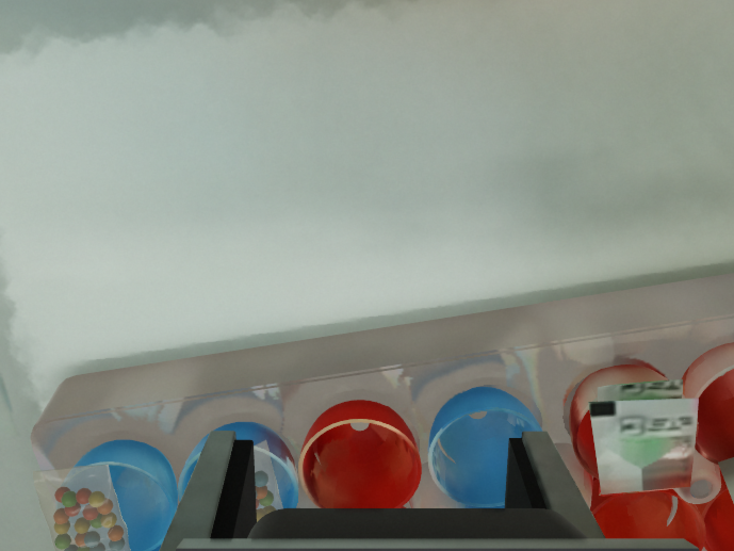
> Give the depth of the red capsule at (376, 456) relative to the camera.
approx. 0.226m
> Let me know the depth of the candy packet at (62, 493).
approx. 0.204m
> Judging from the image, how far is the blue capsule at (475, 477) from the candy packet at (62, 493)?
approx. 0.102m
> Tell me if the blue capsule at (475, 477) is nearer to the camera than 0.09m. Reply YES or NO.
NO
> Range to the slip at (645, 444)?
approx. 0.195m
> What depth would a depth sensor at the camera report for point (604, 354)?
approx. 0.207m
